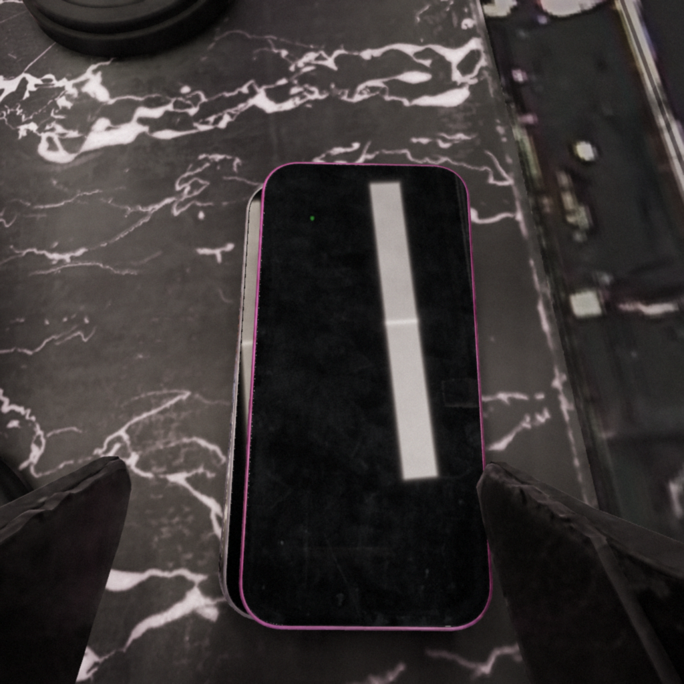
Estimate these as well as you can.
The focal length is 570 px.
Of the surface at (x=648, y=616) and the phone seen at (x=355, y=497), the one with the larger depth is the phone seen at (x=355, y=497).
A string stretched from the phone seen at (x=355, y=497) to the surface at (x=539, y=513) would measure 64 mm.
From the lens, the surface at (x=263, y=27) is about 286 mm away.
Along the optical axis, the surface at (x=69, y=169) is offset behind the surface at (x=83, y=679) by 72 mm.
